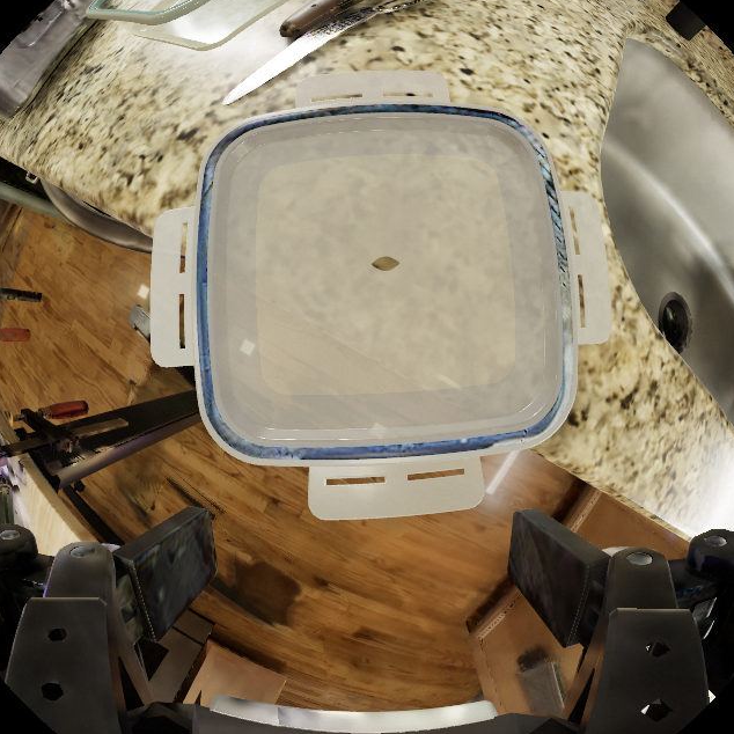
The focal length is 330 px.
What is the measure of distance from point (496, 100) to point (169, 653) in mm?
1756

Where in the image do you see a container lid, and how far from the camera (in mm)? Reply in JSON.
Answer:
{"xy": [464, 362], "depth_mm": 140}

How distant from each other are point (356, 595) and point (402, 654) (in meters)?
0.49

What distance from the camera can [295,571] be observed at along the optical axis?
1.12 m

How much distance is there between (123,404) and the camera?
108.5 cm

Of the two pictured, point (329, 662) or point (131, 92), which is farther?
point (329, 662)

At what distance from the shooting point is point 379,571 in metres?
1.11

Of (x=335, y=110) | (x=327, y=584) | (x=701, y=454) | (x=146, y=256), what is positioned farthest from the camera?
(x=327, y=584)

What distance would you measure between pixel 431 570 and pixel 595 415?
124.0 cm

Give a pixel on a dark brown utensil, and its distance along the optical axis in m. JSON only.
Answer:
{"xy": [306, 22], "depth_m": 0.120}

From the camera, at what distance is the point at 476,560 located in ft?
3.63

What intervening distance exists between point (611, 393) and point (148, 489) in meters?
1.50

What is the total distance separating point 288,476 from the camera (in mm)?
1089

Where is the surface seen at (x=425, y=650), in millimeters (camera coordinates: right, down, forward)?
(276, 1337, 1149)

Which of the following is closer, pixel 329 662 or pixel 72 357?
pixel 72 357

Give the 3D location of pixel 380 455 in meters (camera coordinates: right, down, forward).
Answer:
(0.006, 0.037, 0.135)

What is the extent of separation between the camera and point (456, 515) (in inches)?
42.94

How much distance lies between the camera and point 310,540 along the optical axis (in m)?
1.11

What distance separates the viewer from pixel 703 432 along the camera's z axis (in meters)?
0.14
